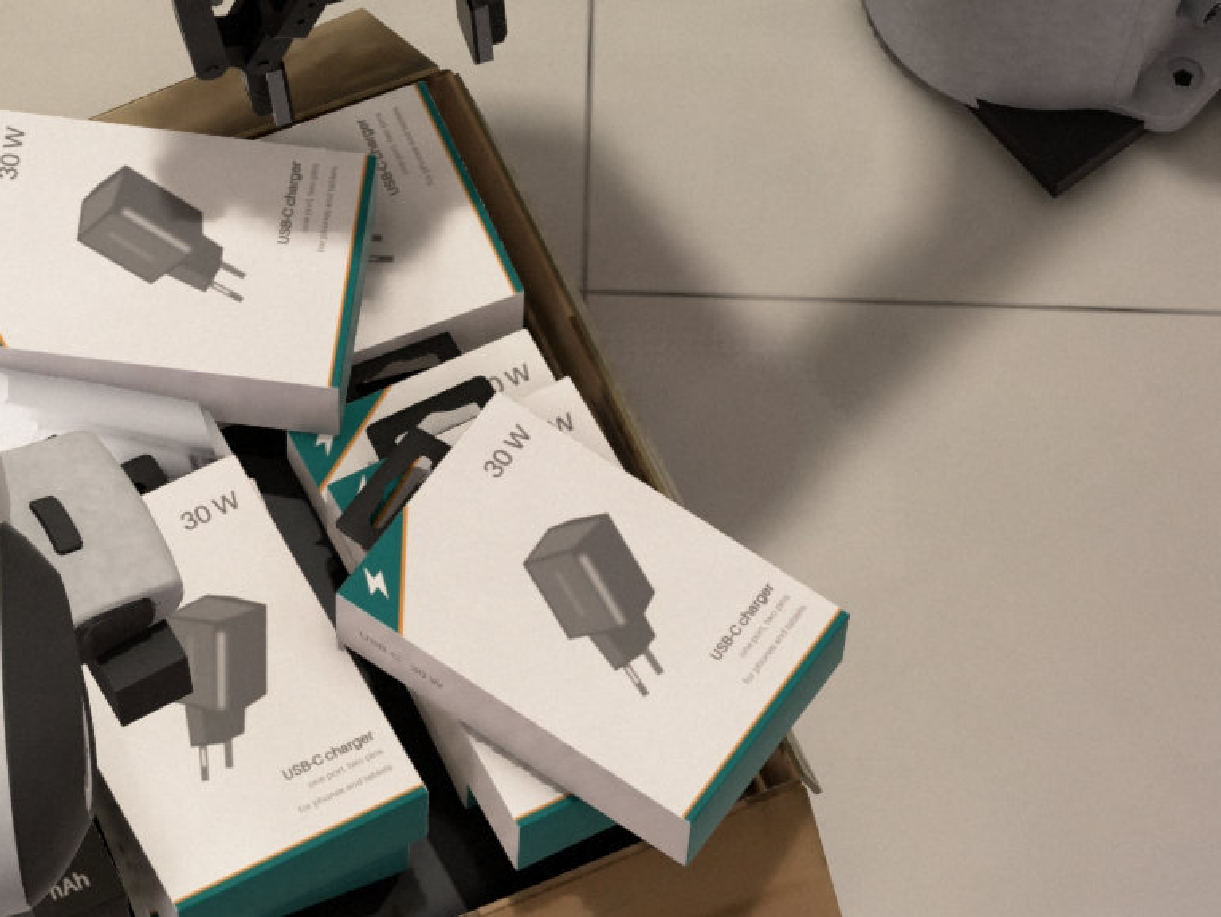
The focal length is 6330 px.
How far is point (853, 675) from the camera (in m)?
2.471
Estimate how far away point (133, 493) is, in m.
1.954
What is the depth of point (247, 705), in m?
2.210
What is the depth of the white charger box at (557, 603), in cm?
224.9
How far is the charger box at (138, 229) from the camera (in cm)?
241.6
